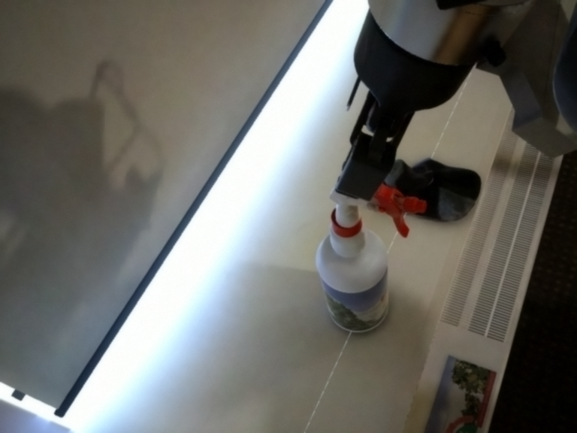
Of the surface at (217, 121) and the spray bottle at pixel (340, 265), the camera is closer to the spray bottle at pixel (340, 265).
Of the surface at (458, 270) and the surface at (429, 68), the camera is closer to the surface at (429, 68).
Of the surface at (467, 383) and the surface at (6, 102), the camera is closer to the surface at (6, 102).
